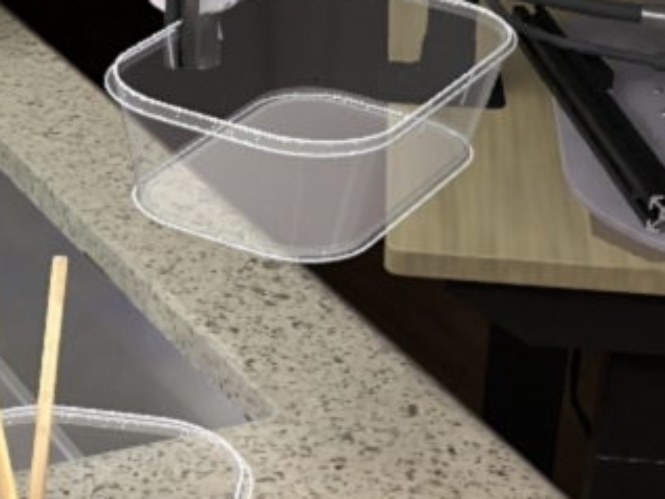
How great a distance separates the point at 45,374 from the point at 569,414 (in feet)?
6.613

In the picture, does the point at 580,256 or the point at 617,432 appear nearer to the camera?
the point at 580,256

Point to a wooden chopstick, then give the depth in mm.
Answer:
(5, 485), 933 mm

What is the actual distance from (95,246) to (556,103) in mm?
443

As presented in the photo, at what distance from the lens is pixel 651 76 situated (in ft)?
5.587

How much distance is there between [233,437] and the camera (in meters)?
1.128

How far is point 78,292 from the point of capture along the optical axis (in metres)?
1.349

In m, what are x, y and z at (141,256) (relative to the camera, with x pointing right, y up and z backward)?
(-0.105, -0.004, -1.298)

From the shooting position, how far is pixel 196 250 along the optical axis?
1.310 meters

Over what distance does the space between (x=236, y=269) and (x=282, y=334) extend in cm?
7.8

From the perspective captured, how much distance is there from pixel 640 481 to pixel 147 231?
0.425 metres

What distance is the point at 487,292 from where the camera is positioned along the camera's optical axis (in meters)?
1.468

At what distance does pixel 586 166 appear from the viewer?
5.091 feet

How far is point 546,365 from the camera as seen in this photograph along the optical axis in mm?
2404

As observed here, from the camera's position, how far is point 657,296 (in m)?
1.466

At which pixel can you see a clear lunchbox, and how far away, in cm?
(326, 166), 91.9 cm

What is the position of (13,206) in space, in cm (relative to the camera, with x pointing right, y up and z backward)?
(-19.3, 2.6, -142.0)

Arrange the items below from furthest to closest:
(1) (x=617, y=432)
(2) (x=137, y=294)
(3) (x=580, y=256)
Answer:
(1) (x=617, y=432) > (3) (x=580, y=256) > (2) (x=137, y=294)
